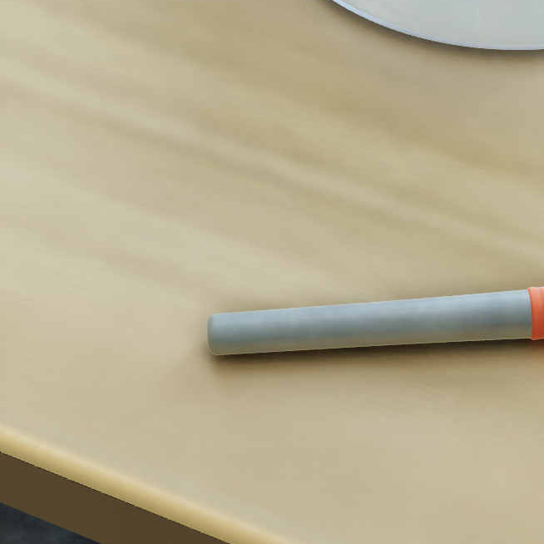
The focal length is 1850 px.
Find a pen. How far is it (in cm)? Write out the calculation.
Position in the image: (274, 325)
Opposite edges: (383, 301), (386, 345)
Apparent size = √((386 - 383)² + (345 - 301)²) = 44 px
Actual size ≈ 1.0 cm
Depth = focal length × actual size / apparent size = 1850 × 1.0 / 44 = 42.0 cm
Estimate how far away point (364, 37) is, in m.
0.501
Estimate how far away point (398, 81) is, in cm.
49.0
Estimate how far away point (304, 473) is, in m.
0.416
